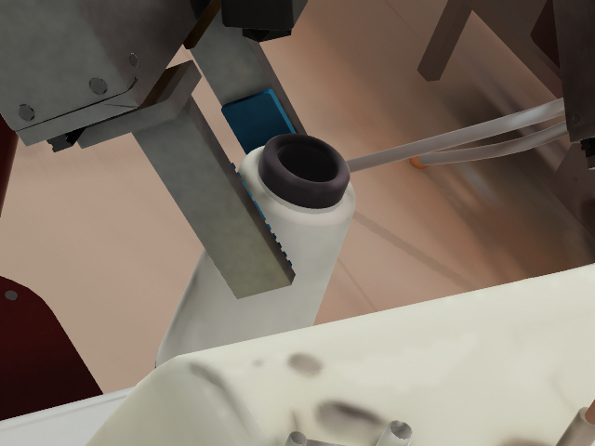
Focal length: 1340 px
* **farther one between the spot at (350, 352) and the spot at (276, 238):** The spot at (276, 238).
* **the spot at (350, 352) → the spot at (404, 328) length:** 2.0 centimetres.
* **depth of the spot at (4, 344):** 124.7 centimetres.
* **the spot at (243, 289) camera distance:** 46.6 centimetres.
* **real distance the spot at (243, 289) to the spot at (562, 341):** 14.9 centimetres.
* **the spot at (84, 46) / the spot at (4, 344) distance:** 91.2 centimetres.
